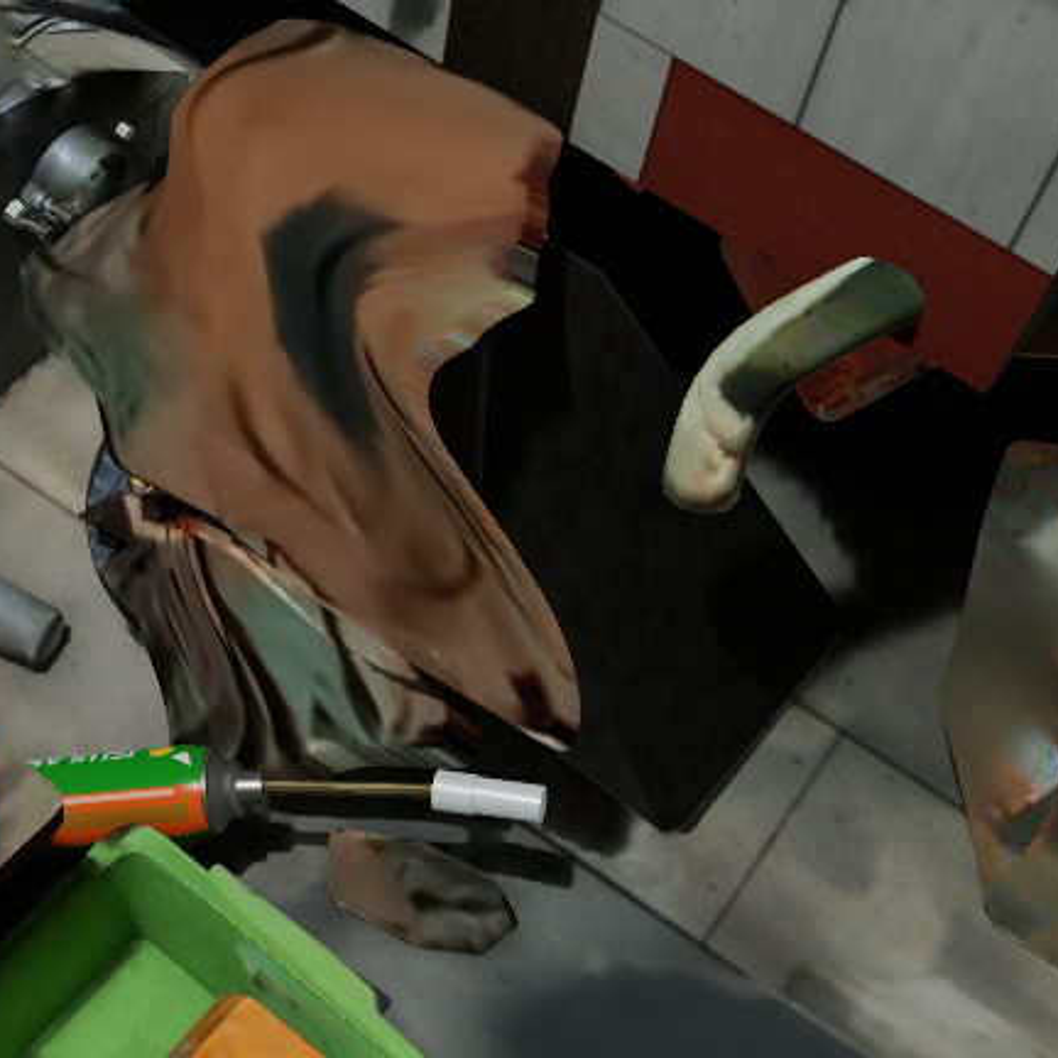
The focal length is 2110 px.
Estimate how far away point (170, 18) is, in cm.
154.9
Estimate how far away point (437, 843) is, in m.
1.25
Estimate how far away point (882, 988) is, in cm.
124.4
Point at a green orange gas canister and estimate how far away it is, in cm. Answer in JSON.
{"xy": [172, 787], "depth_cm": 114.4}
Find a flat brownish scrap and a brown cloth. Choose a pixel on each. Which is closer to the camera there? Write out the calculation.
Flat brownish scrap: pixel (444, 912), depth ≈ 120.3 cm
Brown cloth: pixel (378, 197), depth ≈ 100.4 cm
Compare the depths: 100.4 < 120.3
Closer: brown cloth
